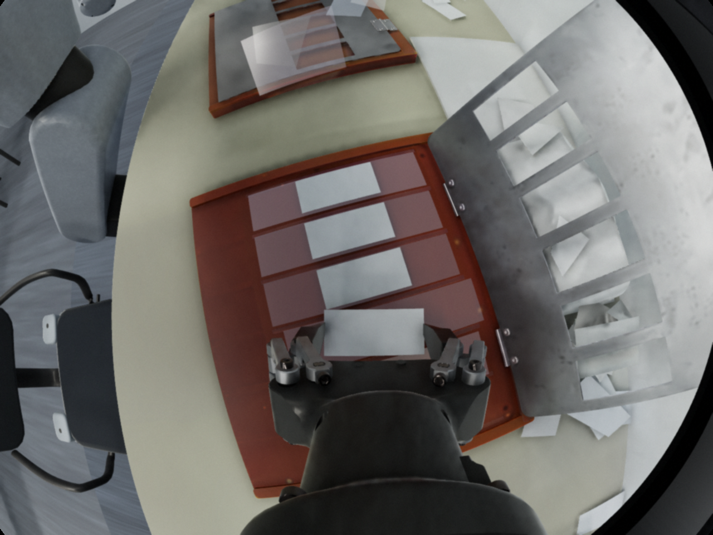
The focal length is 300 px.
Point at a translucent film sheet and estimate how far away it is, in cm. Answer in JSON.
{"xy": [273, 69], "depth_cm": 31.9}
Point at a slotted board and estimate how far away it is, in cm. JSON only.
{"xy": [526, 382], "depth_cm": 22.1}
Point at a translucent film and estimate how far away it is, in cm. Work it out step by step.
Location: (284, 247)
Edges: (257, 256), (435, 208)
Size in the image = √((435 − 257)² + (256 − 208)²) = 184 px
Real size ≈ 17.1 cm
Distance = focal length × real size ÷ size in the image = 300 × 17.1 ÷ 184 = 27.9 cm
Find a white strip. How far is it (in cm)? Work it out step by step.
Location: (369, 324)
Edges: (324, 333), (423, 331)
Size in the image = √((423 − 324)² + (333 − 331)²) = 99 px
Real size ≈ 7.5 cm
Distance = focal length × real size ÷ size in the image = 300 × 7.5 ÷ 99 = 22.7 cm
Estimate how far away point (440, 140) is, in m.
0.27
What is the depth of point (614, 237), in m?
0.19
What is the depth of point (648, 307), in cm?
21.5
